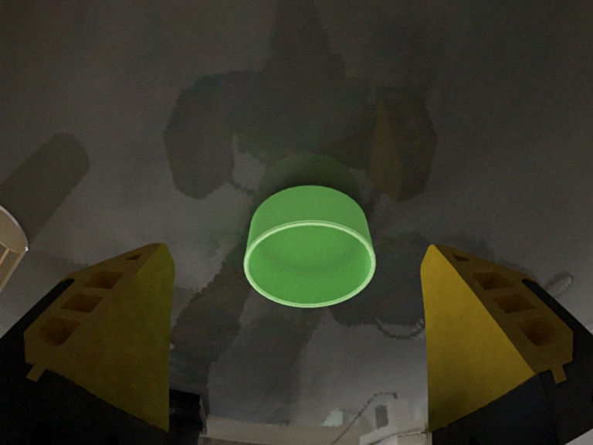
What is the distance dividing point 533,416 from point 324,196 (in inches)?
3.37

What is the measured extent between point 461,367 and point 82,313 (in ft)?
0.321

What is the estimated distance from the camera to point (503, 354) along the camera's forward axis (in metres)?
0.050

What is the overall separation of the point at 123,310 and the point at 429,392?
0.318 ft

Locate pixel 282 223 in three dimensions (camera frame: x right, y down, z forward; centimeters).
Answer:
(-0.4, 0.0, 9.1)

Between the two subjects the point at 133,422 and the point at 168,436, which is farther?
the point at 168,436

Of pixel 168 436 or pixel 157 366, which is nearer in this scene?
pixel 157 366

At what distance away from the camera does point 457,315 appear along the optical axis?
0.074 metres

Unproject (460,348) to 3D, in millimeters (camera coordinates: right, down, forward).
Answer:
(45, 34, 70)

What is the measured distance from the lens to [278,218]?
9.4cm

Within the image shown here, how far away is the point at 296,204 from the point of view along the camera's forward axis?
0.316 feet

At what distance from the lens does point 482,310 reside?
6.1 cm

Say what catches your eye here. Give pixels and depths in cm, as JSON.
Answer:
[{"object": "green lid", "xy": [308, 236], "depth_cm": 11.9}]

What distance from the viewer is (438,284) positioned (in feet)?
0.292

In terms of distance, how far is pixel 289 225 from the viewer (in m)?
0.090

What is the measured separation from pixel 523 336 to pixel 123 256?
0.110 m

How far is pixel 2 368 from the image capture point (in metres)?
0.036

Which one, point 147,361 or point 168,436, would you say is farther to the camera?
point 168,436
